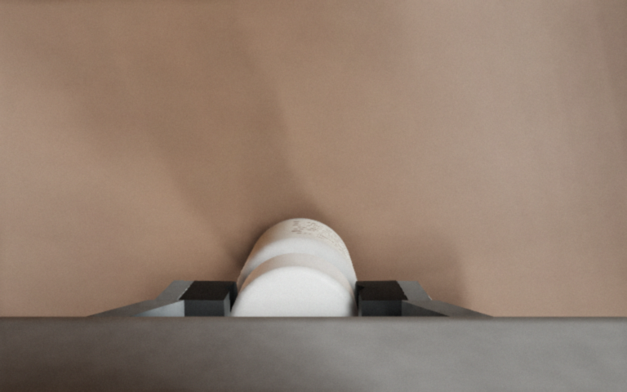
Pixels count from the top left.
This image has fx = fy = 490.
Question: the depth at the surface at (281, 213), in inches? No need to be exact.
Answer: About 6 inches.

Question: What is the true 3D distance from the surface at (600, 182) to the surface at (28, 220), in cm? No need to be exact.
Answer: About 19 centimeters.

